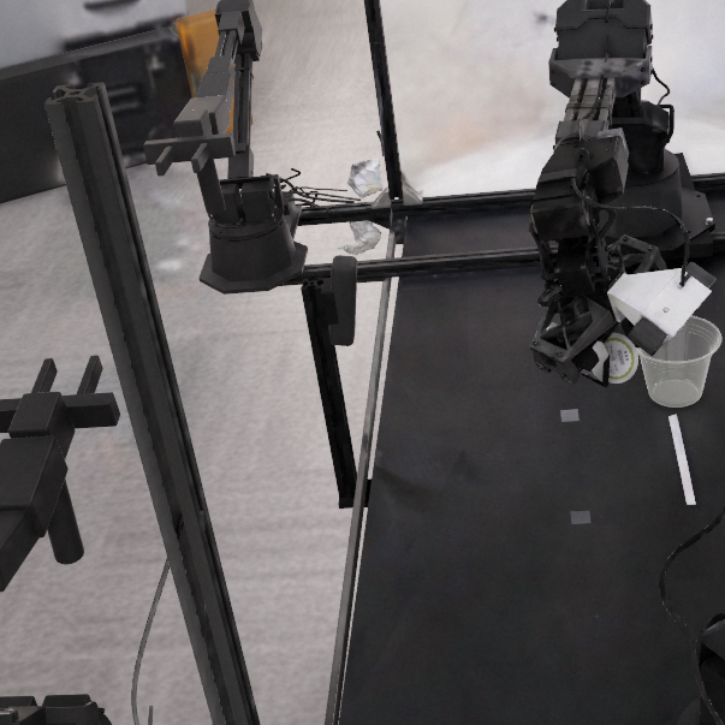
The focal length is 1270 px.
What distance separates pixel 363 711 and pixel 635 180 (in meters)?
0.802

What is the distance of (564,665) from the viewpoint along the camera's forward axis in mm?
1086

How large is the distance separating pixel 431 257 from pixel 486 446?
39.6 cm

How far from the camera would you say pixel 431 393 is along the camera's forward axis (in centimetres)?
144.9

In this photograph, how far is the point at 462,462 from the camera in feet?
4.385

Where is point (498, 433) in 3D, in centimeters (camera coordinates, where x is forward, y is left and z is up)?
(137.0, -14.7, -7.7)

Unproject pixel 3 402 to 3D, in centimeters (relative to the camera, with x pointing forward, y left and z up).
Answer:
(101.7, 28.8, -3.2)

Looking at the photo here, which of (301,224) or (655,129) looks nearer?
(655,129)

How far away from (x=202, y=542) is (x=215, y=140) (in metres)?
0.858

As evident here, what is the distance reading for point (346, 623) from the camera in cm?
117.2

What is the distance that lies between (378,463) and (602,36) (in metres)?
0.502

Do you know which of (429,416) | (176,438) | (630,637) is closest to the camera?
(176,438)

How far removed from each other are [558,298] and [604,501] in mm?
227

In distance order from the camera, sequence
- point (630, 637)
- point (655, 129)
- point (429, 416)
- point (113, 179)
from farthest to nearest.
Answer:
point (655, 129) > point (429, 416) > point (630, 637) > point (113, 179)

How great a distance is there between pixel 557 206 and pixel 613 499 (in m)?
0.338

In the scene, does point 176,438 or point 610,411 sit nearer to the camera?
point 176,438

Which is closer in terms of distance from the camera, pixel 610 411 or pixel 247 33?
pixel 610 411

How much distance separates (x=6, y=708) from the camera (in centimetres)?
92.4

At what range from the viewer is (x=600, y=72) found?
1249 mm

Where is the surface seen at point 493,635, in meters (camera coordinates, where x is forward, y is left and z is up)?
(1.126, -0.116, -0.242)

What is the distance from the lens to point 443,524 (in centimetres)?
125.8

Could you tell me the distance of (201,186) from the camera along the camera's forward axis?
4.881 feet

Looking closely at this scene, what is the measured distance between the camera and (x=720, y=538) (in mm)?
1190
